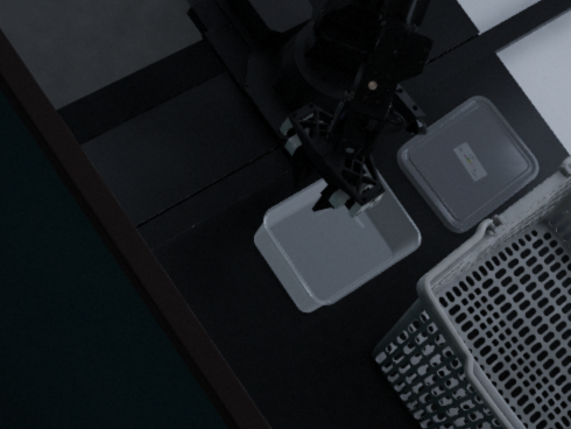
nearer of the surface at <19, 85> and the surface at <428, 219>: the surface at <19, 85>
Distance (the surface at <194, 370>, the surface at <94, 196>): 0.2 m
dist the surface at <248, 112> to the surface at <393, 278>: 0.3 m
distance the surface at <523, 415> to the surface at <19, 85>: 0.8 m
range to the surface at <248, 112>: 1.8 m
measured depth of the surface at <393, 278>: 1.7 m
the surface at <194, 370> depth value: 1.3 m
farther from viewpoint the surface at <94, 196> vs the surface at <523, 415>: the surface at <523, 415>
